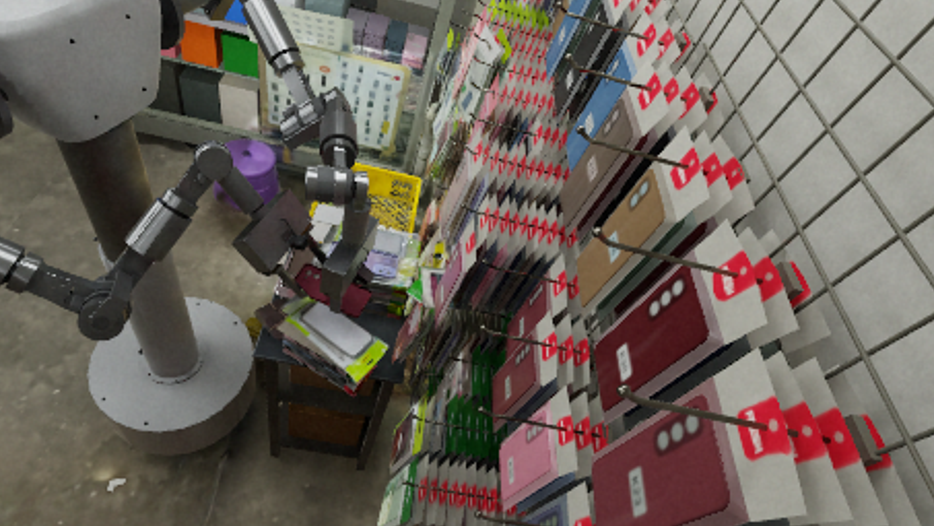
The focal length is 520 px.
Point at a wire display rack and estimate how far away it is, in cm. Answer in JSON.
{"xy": [930, 279], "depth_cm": 29.7}
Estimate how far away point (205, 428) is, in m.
1.698
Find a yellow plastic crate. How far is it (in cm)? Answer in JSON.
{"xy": [380, 176], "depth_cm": 177.8}
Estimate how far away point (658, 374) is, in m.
0.454
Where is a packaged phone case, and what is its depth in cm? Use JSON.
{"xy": [306, 322], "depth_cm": 115.7}
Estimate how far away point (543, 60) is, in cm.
118.5
